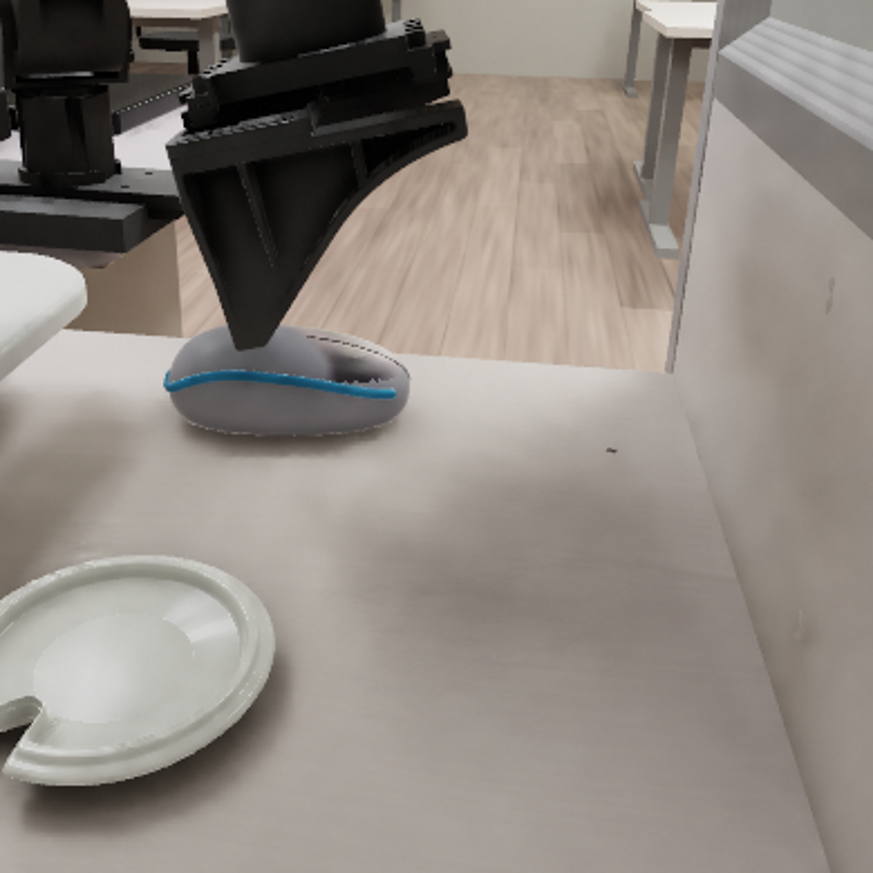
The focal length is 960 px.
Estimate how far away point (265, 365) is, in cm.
39.7
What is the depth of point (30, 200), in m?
0.646
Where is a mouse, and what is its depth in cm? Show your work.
Position in the image: (314, 386)
Endpoints: (163, 379), (409, 379)
Apparent size = 409 - 163 = 246 px
Physical size ≈ 10.5 cm
Depth = focal length * physical size / apparent size = 960 * 10.5 / 246 = 41.0 cm
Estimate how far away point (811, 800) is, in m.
0.236
